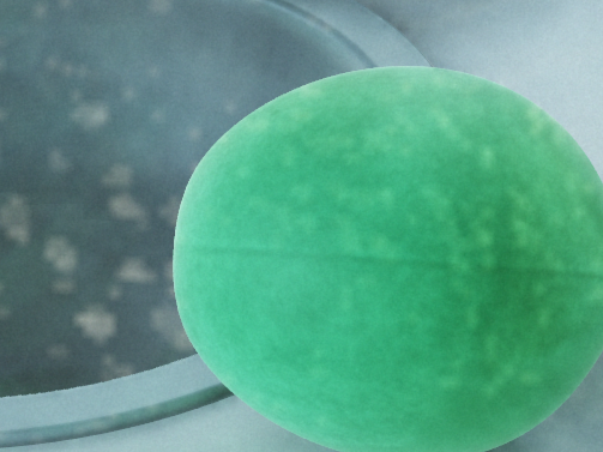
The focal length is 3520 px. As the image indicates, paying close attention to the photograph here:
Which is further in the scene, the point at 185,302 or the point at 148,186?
the point at 148,186

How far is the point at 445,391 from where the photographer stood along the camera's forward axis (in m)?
0.528

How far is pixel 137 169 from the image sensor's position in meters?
0.706

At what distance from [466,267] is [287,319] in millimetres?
29

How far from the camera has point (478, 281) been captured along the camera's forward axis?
0.523 metres

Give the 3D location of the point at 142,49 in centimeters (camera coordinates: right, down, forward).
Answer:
(-3.2, -3.5, 70.2)

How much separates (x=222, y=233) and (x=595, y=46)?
149 mm

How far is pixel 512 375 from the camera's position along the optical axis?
20.85 inches

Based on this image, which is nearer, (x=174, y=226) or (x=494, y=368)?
(x=494, y=368)

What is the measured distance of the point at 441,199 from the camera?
0.523 metres

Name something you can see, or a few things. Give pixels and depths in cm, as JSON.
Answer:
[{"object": "green toy fruit", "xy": [357, 266], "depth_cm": 52.3}]

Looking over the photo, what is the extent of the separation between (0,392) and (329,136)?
17.4cm

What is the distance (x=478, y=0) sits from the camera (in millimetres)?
680

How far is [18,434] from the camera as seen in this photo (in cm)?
57.0

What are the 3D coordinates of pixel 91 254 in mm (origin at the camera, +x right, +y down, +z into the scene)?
(-42, 6, 704)

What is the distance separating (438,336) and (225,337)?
0.035m

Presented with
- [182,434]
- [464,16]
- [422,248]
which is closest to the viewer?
[422,248]

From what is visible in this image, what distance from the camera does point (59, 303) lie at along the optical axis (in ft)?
2.301
